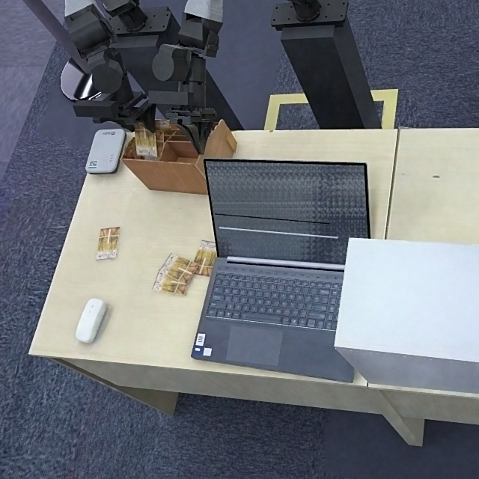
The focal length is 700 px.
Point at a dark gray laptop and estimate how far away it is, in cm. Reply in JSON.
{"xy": [245, 309], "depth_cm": 150.4}
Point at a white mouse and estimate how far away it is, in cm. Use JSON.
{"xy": [85, 334], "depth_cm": 156.9}
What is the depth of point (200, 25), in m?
1.431
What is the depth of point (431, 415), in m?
1.623
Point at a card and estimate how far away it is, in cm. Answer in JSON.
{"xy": [185, 267], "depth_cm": 159.9}
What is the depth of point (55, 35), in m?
2.776
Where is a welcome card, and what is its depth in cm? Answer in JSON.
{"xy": [112, 238], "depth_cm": 169.1}
